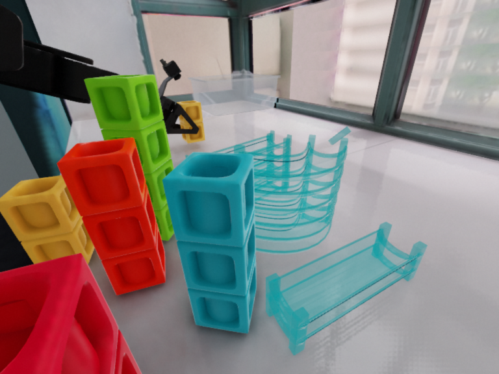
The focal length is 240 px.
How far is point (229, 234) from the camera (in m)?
0.14
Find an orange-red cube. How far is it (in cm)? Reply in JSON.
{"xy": [130, 280], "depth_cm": 22.1}
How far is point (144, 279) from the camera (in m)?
0.23
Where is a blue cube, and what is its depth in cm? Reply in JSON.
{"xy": [207, 275], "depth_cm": 16.6}
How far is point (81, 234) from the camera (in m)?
0.26
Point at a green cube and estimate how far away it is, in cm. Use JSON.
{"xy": [119, 110], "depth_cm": 21.8}
